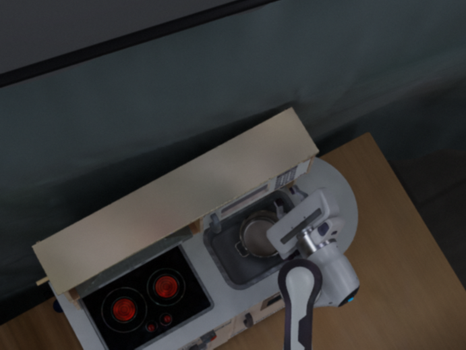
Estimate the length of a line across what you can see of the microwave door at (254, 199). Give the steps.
Actual size ~ 27.0 cm
Edge pixels: (203, 228), (306, 171)
Size in the image = sqrt((306 - 203)**2 + (228 - 171)**2) = 118 px
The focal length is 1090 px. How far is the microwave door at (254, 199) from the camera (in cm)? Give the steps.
Distance = focal length * actual size / size in the image = 1090 * 27.0 / 118 = 249.4 cm
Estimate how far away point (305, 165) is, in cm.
240.9
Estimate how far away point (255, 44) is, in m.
1.978
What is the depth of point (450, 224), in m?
3.995
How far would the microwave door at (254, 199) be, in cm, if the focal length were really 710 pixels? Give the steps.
Distance = focal length * actual size / size in the image = 710 * 27.0 / 118 = 162.5 cm
